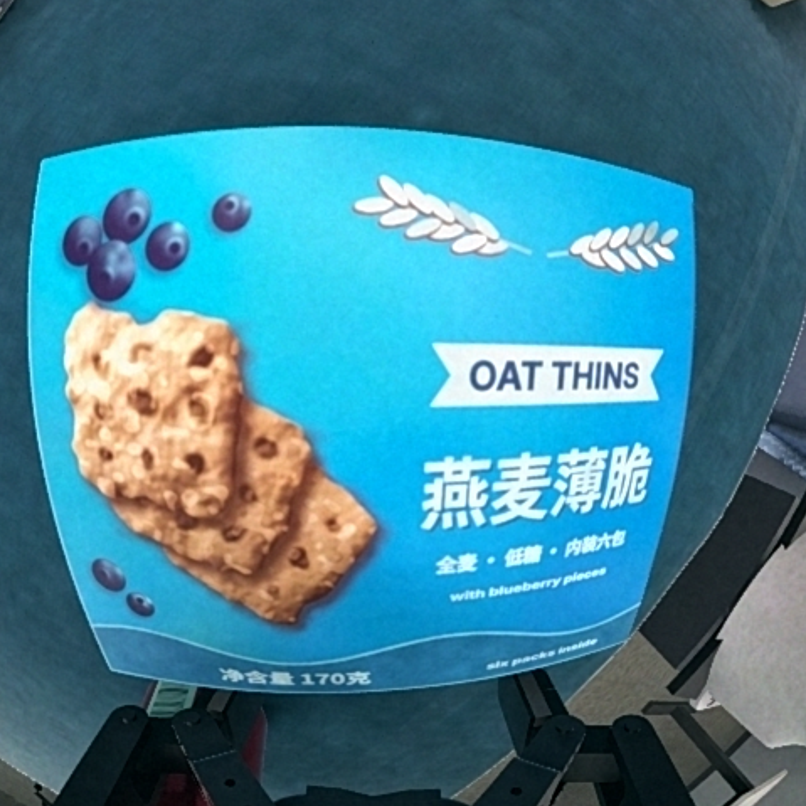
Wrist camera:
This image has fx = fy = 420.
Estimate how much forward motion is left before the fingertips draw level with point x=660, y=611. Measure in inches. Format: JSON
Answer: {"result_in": 4.1}
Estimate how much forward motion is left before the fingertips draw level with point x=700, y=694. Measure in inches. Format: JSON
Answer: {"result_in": 2.5}
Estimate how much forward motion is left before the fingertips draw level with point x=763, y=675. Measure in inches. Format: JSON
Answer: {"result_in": 0.6}
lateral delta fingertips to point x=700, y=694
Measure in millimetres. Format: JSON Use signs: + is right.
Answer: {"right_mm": 228}
